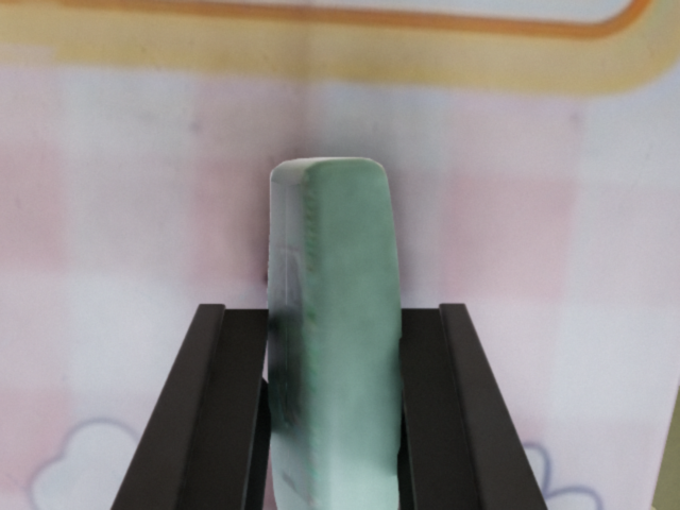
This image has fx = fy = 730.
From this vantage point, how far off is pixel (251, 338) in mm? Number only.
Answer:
119
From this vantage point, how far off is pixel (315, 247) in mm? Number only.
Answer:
111
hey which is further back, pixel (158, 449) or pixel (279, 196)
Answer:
pixel (279, 196)
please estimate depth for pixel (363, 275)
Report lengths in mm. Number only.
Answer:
113
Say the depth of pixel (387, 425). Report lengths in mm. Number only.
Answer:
119
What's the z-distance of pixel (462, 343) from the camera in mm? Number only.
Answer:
116
